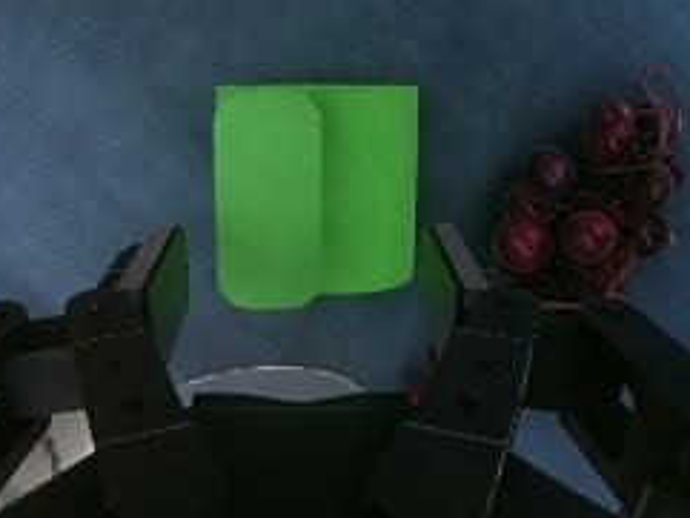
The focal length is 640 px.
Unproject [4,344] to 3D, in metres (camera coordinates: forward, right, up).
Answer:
(0.097, -0.057, -0.015)

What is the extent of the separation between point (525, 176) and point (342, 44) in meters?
0.077

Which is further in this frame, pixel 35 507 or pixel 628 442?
pixel 628 442

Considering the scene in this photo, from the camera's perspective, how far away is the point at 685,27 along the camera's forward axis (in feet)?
0.707

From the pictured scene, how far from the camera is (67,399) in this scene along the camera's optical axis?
0.355 feet

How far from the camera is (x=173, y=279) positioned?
0.455ft

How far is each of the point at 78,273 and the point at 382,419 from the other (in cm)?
17.3

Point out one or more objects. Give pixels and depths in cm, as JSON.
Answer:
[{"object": "green block", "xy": [353, 176], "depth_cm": 18.2}, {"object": "dark red grapes", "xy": [634, 218], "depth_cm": 20.9}]

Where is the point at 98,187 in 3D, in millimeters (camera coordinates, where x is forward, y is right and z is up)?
(215, -87, 24)

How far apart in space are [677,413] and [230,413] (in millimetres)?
63

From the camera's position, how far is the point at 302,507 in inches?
2.73

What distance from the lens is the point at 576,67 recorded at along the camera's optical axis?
0.217 metres

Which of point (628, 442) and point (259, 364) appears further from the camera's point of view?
point (259, 364)

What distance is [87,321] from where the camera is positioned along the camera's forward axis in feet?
0.338

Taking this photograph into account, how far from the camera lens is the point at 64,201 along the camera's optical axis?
0.216 meters

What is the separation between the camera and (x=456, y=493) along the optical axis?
60mm
